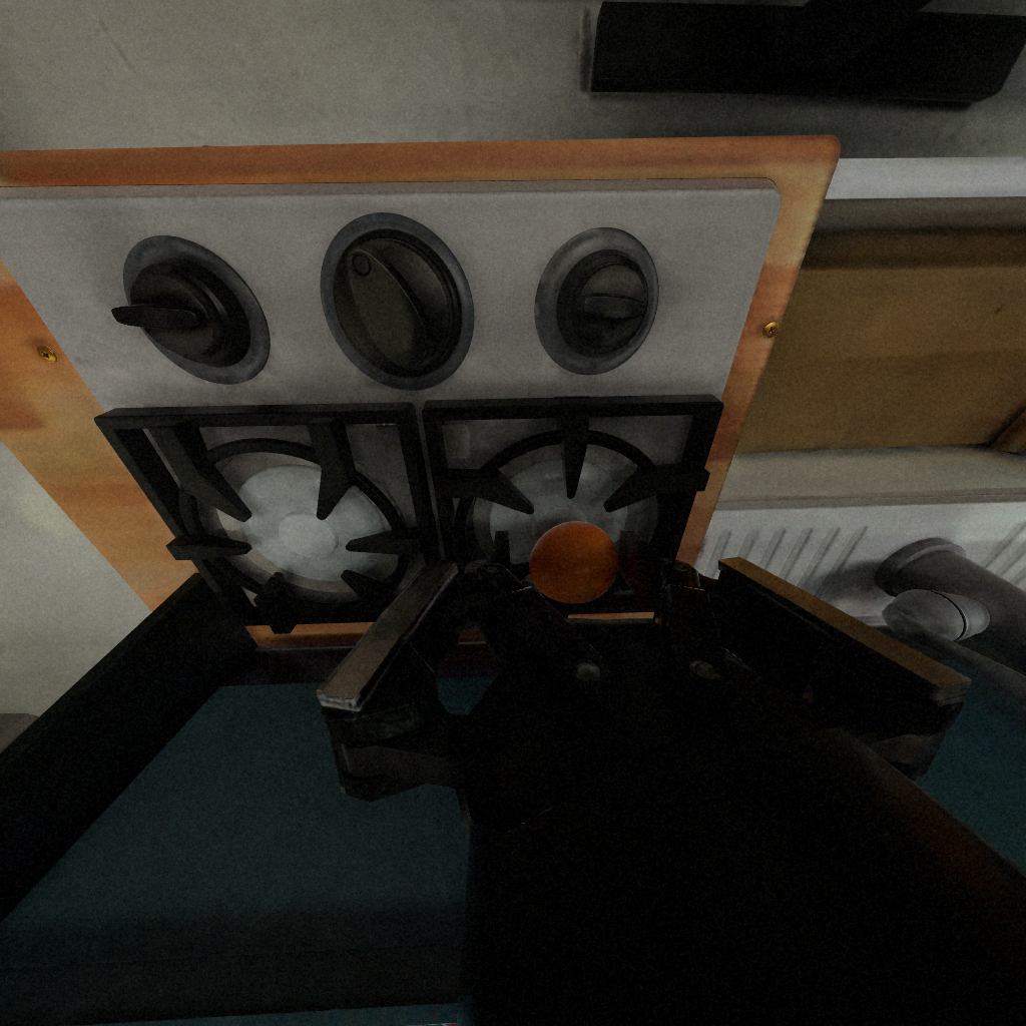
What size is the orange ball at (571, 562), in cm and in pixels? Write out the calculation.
Physical span ≈ 4.2 cm
Endpoints: (529, 562), (618, 562)
Span in pixels = 618 - 529 = 89 px
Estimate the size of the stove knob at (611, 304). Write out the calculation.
Physical span ≈ 3.5 cm
Endpoints: (557, 304), (648, 304)
Span in pixels = 648 - 557 = 91 px
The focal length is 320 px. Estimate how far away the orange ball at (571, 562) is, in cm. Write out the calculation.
Distance from the camera = focal length · physical span / span in pixels = 320 · 4.2 / 89 = 15.1 cm
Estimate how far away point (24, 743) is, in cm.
13.7
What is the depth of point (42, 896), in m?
0.12
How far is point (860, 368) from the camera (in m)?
0.25
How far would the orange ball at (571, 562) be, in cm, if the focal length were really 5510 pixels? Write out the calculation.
Distance from the camera = focal length · physical span / span in pixels = 5510 · 4.2 / 89 = 260.0 cm
